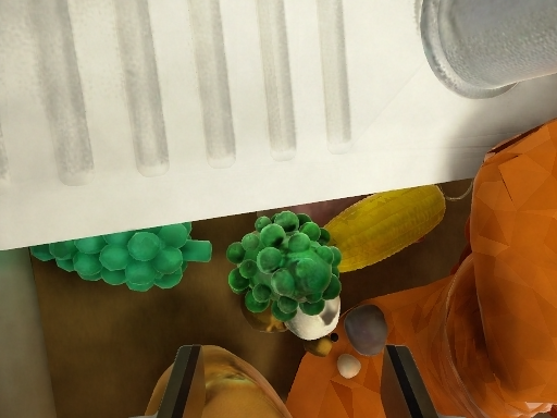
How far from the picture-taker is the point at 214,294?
227mm

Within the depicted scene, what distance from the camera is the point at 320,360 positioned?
0.22 m

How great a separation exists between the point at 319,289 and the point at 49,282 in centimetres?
13.0

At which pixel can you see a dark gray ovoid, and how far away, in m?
(367, 317), 0.201 m

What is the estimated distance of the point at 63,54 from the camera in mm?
103

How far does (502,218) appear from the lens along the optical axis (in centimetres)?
12.4

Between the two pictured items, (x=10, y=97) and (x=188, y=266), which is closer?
(x=10, y=97)

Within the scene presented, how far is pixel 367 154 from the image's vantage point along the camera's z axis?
135 mm

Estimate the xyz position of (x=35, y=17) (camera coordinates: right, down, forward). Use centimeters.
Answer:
(-5.6, -4.4, 10.0)

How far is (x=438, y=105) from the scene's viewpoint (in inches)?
5.59

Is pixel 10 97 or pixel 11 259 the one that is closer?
pixel 10 97

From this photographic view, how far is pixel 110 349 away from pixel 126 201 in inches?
5.07

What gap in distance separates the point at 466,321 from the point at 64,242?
0.511 ft

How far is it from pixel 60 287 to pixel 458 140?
0.18 metres

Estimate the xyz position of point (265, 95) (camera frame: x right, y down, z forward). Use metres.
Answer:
(-0.004, -0.032, 0.122)

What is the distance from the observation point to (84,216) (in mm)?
108

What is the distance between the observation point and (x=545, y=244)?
12.1cm

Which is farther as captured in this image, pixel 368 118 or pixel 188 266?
pixel 188 266
